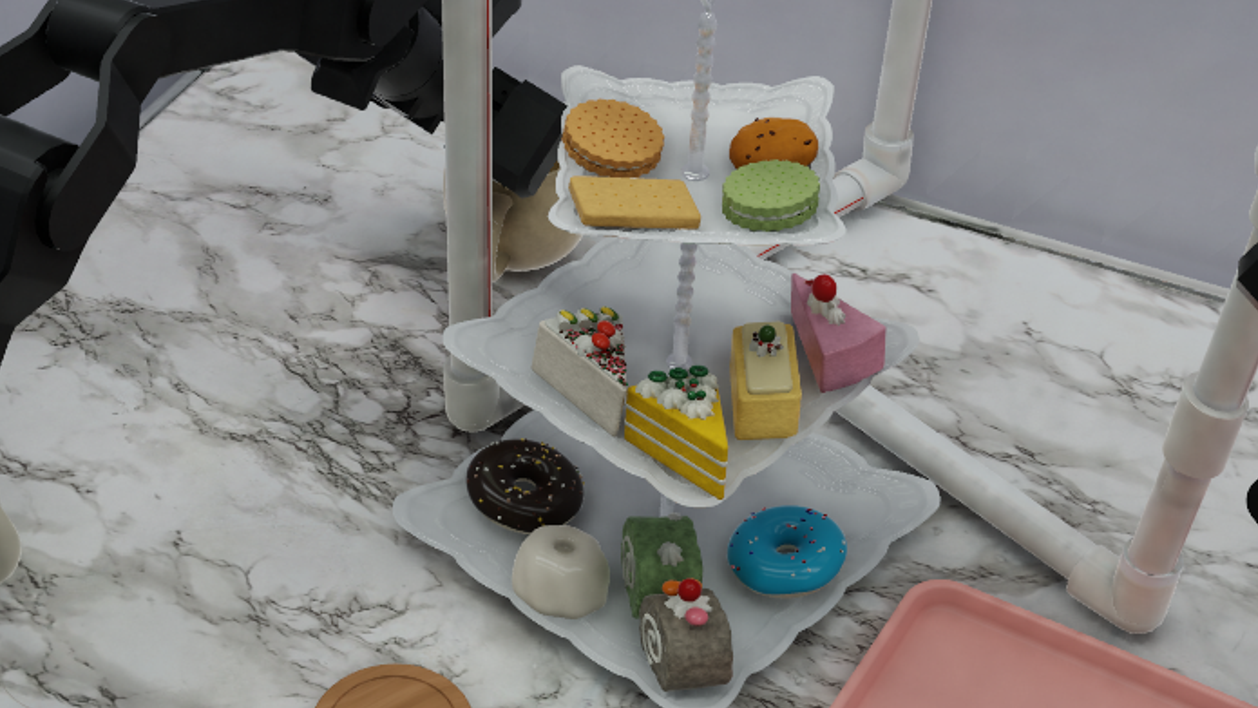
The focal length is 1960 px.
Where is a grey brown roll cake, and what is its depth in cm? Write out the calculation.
Pixel: (681, 652)
Opposite edges: (676, 581), (694, 689)
Size in pixels = √((694 − 676)² + (689 − 581)²) = 109 px
Actual size ≈ 5.8 cm
Depth = focal length × actual size / size in pixels = 1960 × 5.8 / 109 = 104.3 cm
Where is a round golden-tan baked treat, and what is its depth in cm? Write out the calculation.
Pixel: (590, 127)
Opposite edges: (563, 130), (662, 146)
Size in pixels = √((662 − 563)² + (146 − 130)²) = 100 px
Actual size ≈ 5.0 cm
Depth = focal length × actual size / size in pixels = 1960 × 5.0 / 100 = 98.0 cm
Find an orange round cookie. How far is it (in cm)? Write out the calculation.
Pixel: (744, 145)
Opposite edges: (729, 144), (817, 140)
Size in pixels = √((817 − 729)² + (144 − 140)²) = 88 px
Actual size ≈ 4.3 cm
Depth = focal length × actual size / size in pixels = 1960 × 4.3 / 88 = 95.8 cm
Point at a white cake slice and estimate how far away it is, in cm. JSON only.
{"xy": [571, 364], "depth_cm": 101.2}
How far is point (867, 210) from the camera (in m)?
1.377
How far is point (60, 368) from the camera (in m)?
1.247
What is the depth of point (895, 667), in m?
1.072
